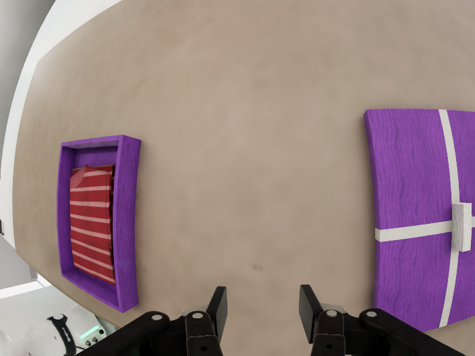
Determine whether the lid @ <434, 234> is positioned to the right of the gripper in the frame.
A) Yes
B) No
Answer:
A
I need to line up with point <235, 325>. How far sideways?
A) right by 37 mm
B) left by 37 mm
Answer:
B
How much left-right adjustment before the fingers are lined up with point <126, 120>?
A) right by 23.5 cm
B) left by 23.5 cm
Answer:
B
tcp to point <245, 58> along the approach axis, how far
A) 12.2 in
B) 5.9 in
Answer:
B
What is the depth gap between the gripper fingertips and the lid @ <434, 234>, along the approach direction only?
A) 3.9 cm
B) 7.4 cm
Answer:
B
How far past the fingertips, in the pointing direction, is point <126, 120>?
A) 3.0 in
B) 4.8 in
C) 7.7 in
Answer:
C
